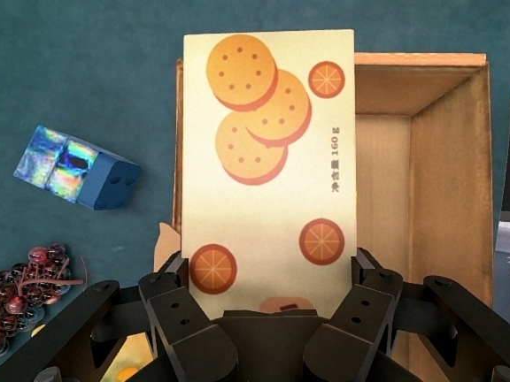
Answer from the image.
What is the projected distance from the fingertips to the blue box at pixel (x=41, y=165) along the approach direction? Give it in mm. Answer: 125 millimetres.
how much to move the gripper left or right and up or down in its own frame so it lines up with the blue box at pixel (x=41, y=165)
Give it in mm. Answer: Left by 240 millimetres, up by 39 millimetres.
